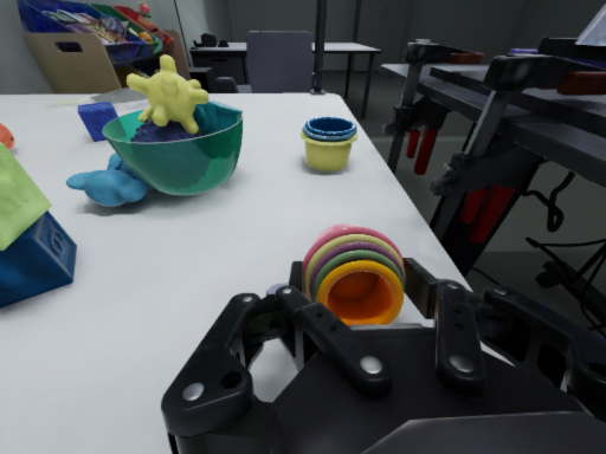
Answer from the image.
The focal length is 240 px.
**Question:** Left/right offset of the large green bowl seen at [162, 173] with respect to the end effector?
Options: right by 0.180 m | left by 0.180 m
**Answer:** left by 0.180 m

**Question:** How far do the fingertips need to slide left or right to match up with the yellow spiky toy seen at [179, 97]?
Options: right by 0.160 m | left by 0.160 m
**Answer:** left by 0.160 m

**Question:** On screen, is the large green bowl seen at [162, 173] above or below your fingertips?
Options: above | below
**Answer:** above

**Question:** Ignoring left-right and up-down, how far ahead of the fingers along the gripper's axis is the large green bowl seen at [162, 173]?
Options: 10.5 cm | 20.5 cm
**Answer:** 10.5 cm

